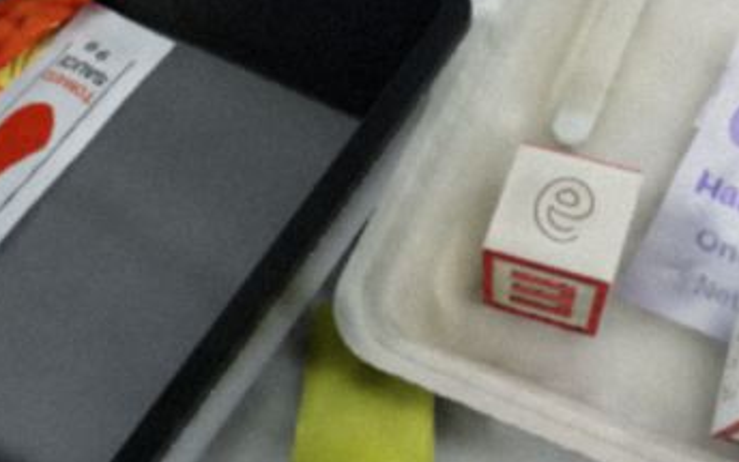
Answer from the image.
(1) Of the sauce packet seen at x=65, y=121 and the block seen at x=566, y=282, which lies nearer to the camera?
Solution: the block
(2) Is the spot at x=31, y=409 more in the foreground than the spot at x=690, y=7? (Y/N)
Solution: Y
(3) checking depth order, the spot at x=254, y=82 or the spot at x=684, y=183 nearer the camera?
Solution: the spot at x=684, y=183
